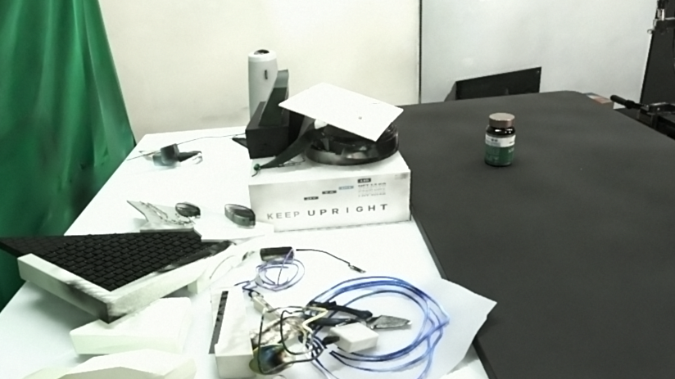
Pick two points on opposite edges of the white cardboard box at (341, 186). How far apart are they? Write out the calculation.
True size ≈ 32.7 cm
Edge pixels: (249, 195), (409, 181)
Size in the image = √((409 − 249)² + (195 − 181)²) = 161 px
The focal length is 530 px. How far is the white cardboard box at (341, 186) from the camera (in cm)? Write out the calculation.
Depth = focal length × true size ÷ size in the image = 530 × 32.7 ÷ 161 = 107.6 cm
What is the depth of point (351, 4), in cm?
232.9
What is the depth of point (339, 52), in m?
2.41
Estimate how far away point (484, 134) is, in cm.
146.3
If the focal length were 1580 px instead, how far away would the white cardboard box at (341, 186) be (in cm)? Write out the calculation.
Depth = focal length × true size ÷ size in the image = 1580 × 32.7 ÷ 161 = 320.9 cm
